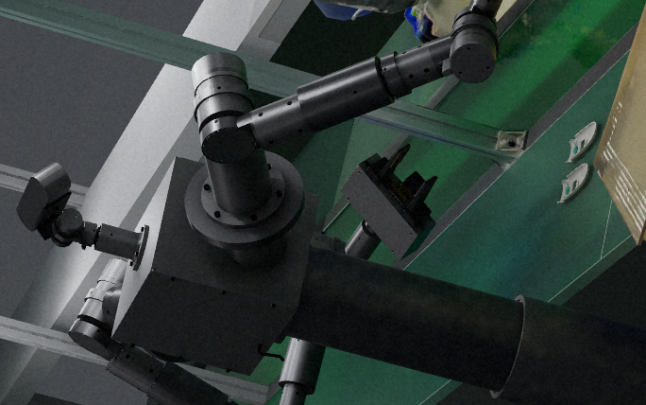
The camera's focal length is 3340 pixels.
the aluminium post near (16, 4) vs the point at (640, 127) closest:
the point at (640, 127)
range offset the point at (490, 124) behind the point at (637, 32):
1.11 m
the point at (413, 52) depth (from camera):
4.36 m
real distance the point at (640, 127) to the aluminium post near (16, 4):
1.24 m
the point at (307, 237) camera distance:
4.72 m
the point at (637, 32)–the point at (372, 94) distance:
0.56 m
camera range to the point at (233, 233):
4.59 m
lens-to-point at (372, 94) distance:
4.36 m
